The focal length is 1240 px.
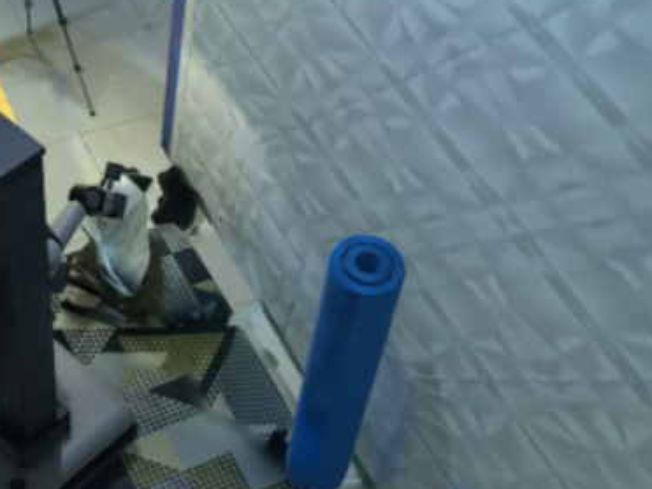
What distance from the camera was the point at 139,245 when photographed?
350.6cm

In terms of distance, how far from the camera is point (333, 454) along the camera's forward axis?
3.050 m

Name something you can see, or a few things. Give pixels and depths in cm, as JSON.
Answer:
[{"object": "rolled blue mat", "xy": [341, 410], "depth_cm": 289.5}, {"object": "ring light tripod", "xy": [76, 65], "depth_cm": 390.1}, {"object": "cloth", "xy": [78, 301], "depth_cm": 344.2}, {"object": "brown folded garment", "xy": [83, 271], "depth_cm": 344.5}]

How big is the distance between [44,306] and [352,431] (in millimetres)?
843

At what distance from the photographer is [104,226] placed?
3.330 meters

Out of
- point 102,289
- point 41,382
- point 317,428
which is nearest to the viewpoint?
point 41,382

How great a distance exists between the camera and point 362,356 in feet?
8.959

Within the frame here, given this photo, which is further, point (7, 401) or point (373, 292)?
point (7, 401)

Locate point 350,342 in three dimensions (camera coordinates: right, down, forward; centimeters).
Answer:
(5.3, 21.0, 268.6)

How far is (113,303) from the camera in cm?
343.1

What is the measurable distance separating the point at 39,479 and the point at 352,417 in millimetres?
753

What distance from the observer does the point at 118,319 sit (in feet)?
11.301

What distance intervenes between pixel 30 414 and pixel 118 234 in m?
0.697

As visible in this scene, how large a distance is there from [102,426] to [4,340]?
1.710 ft

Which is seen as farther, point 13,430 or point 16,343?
point 13,430

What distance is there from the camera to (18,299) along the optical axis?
2.457 m

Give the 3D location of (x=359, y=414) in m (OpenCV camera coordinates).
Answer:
(0.079, 0.401, 2.949)

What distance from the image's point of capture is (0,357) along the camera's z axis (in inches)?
105.14
